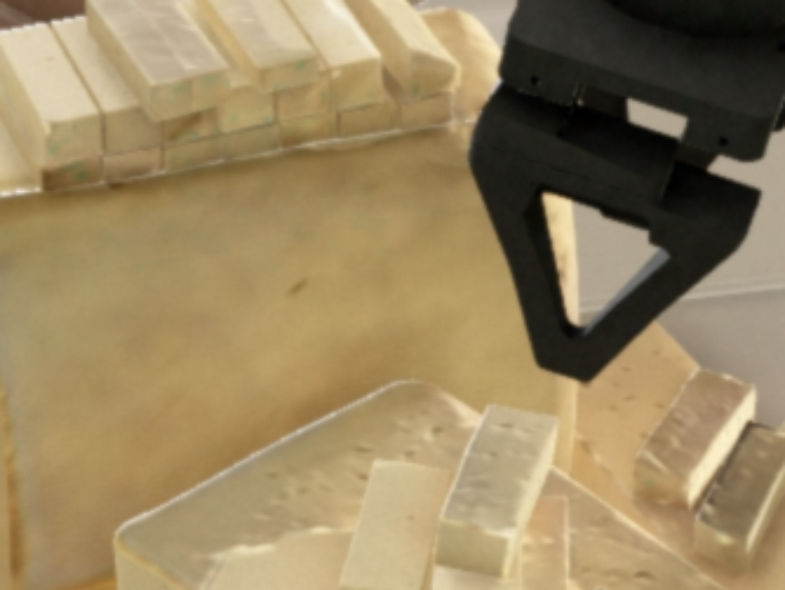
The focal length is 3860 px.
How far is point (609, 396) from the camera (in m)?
1.145
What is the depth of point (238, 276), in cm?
102.0
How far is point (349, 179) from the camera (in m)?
1.022
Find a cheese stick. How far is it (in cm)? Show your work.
Pixel: (494, 499)
Edge pixels: (456, 475), (533, 505)
Span in pixels = √((533 - 456)² + (505 - 475)²) = 83 px
True span ≈ 2.1 cm
Distance = focal length · true span / span in pixels = 3860 · 2.1 / 83 = 97.7 cm
